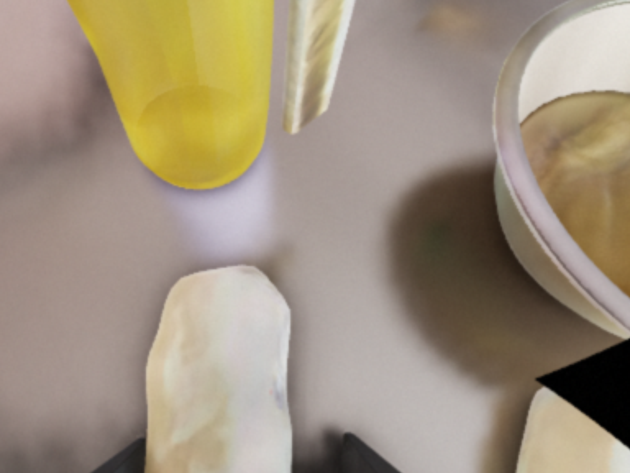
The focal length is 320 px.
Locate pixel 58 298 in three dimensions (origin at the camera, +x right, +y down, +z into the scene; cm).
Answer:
(-11.2, 2.7, 11.5)

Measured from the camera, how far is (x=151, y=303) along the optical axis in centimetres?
12.2

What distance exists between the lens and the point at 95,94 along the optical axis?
163mm

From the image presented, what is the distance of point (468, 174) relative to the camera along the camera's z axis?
0.592ft

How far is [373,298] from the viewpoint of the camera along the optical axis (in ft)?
0.468

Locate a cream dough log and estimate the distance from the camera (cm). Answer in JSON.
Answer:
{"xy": [214, 401], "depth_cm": 8.8}

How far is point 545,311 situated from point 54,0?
0.316 m

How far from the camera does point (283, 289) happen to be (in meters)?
0.136

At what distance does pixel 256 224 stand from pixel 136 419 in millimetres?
96

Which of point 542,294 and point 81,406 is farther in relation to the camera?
point 542,294

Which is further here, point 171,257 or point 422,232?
point 422,232

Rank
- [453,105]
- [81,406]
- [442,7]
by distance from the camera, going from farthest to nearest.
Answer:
[442,7] > [453,105] > [81,406]

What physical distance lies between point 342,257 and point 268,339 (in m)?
0.059

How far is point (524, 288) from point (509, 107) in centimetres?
7.9

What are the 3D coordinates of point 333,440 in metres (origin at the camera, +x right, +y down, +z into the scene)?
(0.006, 0.080, 0.114)

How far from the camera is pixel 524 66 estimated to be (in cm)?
13.4

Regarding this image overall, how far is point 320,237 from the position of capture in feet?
0.494

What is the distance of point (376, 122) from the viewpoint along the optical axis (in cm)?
18.6
